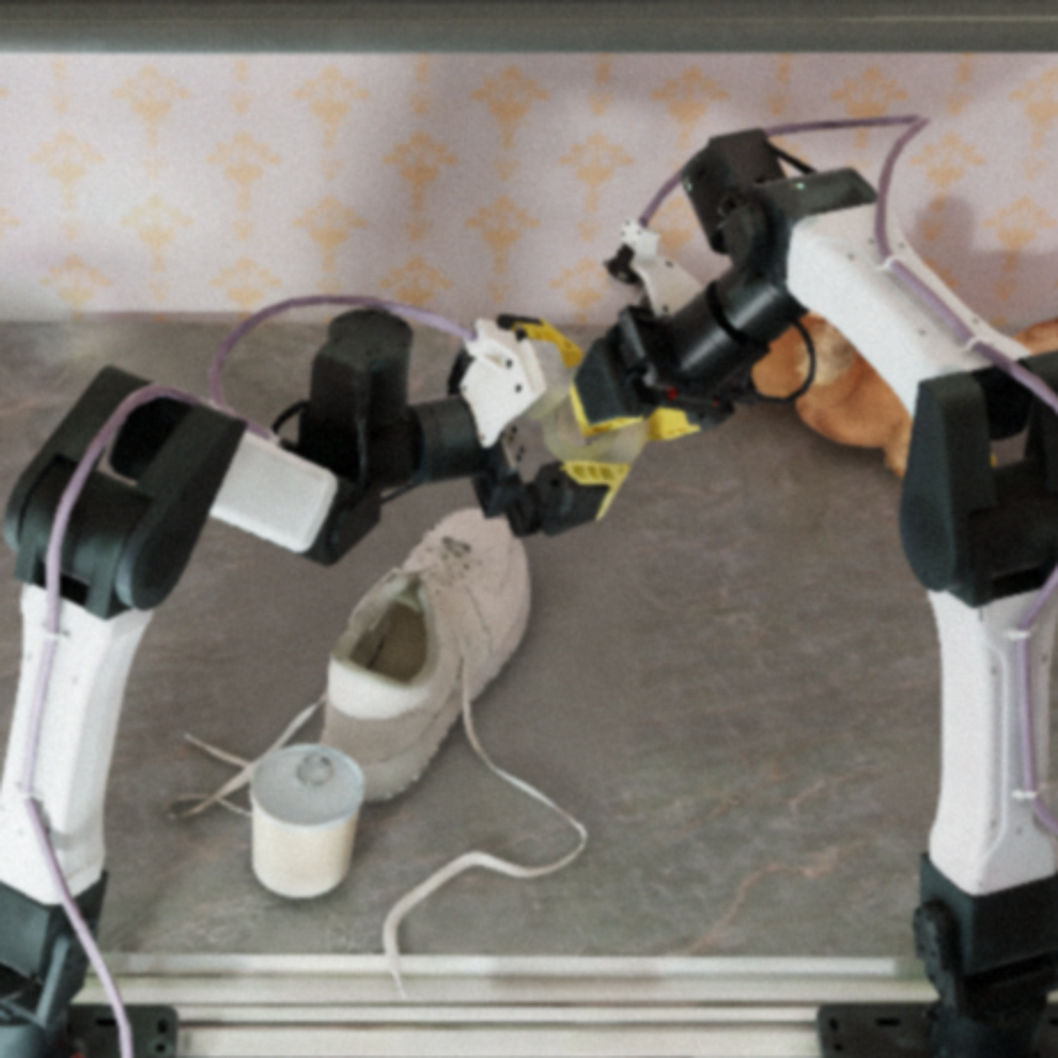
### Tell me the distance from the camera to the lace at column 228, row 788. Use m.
1.85

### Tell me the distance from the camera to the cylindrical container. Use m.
1.72

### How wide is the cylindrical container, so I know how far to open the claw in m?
0.07

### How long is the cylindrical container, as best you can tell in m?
0.10

